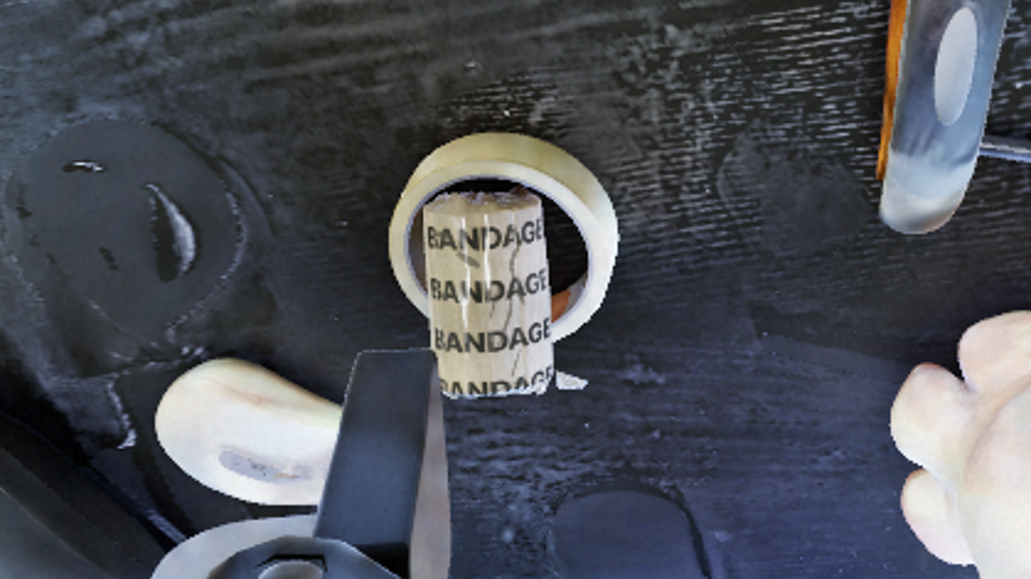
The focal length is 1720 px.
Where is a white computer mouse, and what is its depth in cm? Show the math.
Pixel: (281, 464)
Edges: (224, 492), (271, 372)
Apparent span = √((271 − 224)² + (492 − 372)²) = 129 px
Real span ≈ 6.3 cm
Depth = focal length × real span / apparent span = 1720 × 6.3 / 129 = 84.0 cm
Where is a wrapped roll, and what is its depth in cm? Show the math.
Pixel: (510, 321)
Edges: (482, 192), (495, 393)
Apparent span = √((495 − 482)² + (393 − 192)²) = 201 px
Real span ≈ 8.1 cm
Depth = focal length × real span / apparent span = 1720 × 8.1 / 201 = 69.3 cm
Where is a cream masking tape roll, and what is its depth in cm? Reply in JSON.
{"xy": [481, 149], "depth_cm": 70.5}
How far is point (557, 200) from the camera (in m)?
0.701
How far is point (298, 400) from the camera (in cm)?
79.1
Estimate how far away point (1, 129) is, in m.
0.754
